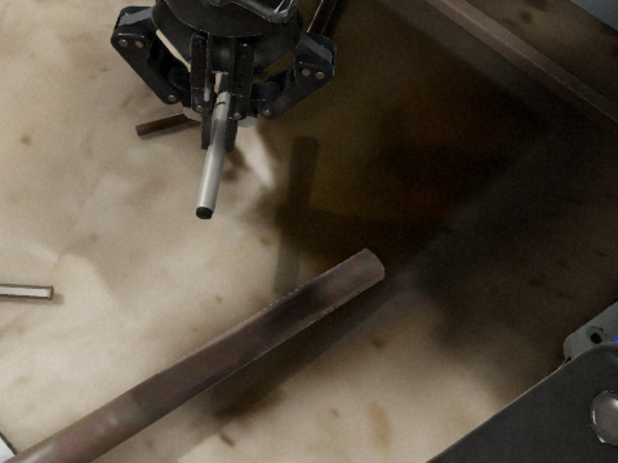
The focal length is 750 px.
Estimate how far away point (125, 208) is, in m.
0.552
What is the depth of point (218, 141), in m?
0.500
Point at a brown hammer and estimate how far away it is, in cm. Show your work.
Location: (62, 444)
Edge pixels: (187, 354), (208, 389)
Apparent size = sqrt((208 - 187)**2 + (389 - 354)**2) = 41 px
Physical size ~ 2.4 cm
Depth = focal length * physical size / apparent size = 750 * 2.4 / 41 = 43.9 cm
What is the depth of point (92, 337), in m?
0.490
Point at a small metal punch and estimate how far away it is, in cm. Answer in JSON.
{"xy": [26, 292], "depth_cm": 49.4}
